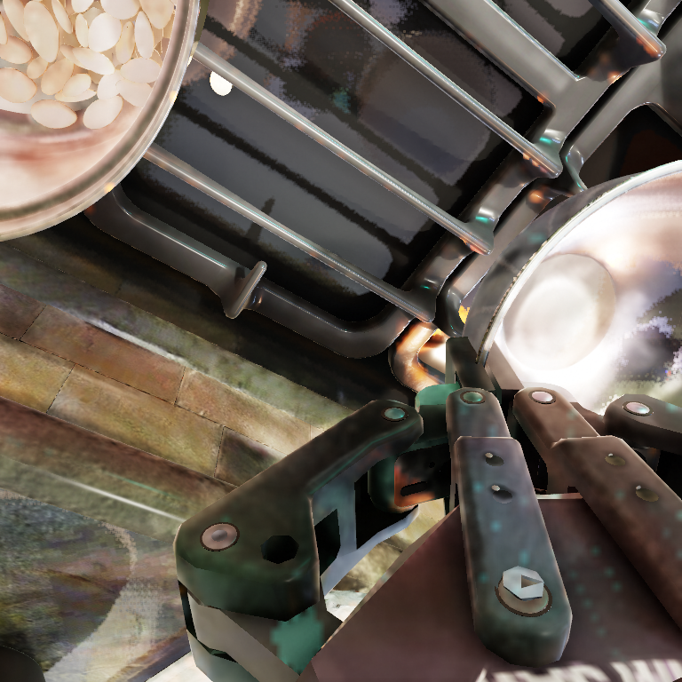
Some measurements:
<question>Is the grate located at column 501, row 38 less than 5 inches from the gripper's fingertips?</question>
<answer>No.</answer>
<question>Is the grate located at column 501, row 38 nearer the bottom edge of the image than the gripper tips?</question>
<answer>No.</answer>
